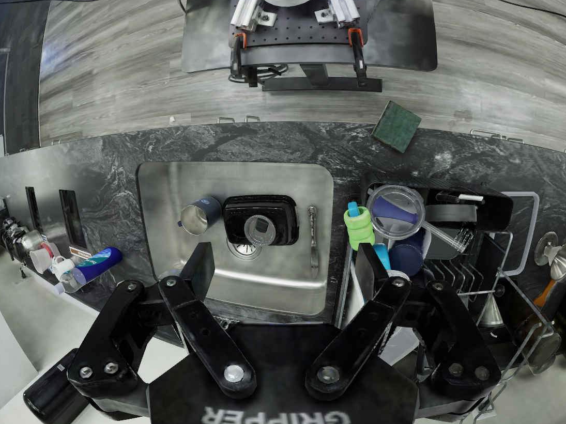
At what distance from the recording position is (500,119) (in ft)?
3.394

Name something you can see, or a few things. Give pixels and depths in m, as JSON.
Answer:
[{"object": "black rectangular container", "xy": [239, 215], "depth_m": 0.697}, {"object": "black dish rack", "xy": [482, 270], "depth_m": 0.388}, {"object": "butter knife", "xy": [311, 209], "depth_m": 0.687}, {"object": "clear round lid", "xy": [260, 233], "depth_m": 0.691}, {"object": "blue mug", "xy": [201, 214], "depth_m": 0.765}]

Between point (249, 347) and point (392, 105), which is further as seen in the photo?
point (392, 105)

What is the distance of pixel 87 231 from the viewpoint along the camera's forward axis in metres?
0.769

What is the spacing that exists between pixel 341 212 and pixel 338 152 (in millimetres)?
127

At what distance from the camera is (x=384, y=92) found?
46.23 inches

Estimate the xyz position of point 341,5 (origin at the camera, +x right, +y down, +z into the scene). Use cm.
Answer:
(11.6, -41.0, 38.7)

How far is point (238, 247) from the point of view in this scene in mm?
808

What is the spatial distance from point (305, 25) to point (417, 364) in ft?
2.256

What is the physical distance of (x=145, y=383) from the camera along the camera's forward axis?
0.064 meters

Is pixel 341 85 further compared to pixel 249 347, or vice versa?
pixel 341 85

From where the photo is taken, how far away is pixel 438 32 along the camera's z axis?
982 mm

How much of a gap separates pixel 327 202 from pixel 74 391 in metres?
0.819

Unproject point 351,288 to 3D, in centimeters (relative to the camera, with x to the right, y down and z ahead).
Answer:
(12.3, 13.9, 44.2)

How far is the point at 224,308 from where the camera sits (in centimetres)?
69.6

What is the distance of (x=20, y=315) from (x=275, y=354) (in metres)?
1.236

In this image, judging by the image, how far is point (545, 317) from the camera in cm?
35.3

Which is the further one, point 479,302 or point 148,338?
point 479,302
